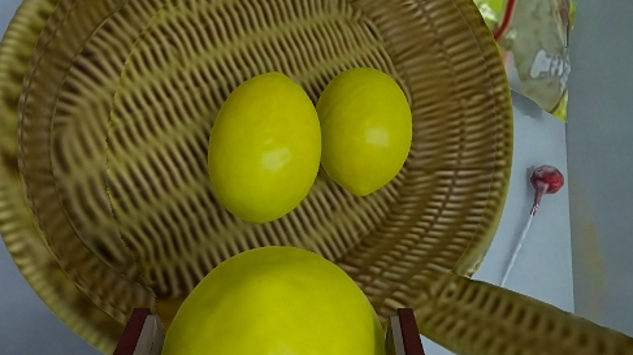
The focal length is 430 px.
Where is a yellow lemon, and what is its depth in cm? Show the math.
Position in the image: (258, 113)
Opposite edges: (264, 74), (264, 222)
Size in pixels = 222 - 74 = 148 px
Actual size ≈ 7.4 cm
Depth = focal length * actual size / size in pixels = 430 * 7.4 / 148 = 21.5 cm
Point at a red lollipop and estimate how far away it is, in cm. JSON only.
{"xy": [547, 177], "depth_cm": 36.3}
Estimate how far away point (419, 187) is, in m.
0.293
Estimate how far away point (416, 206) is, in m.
0.285
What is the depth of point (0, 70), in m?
0.150
